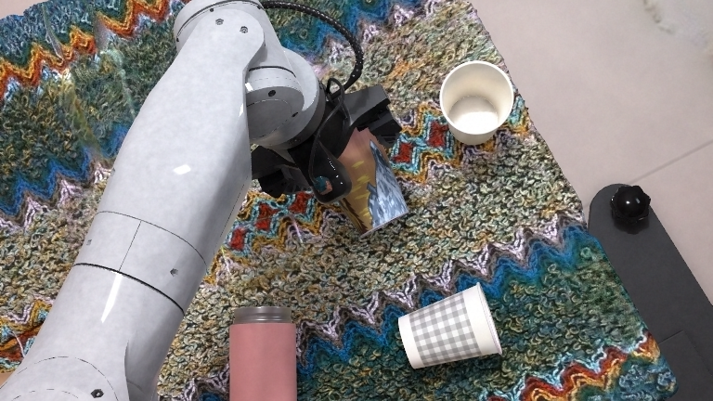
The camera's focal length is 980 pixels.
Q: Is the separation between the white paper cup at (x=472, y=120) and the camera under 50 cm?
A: No
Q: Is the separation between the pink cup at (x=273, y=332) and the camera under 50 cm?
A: No
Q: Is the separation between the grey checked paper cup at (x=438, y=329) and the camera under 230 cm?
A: Yes
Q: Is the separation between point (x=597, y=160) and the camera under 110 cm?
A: No
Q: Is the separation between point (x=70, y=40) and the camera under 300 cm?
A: Yes
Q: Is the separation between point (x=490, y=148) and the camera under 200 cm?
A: Yes
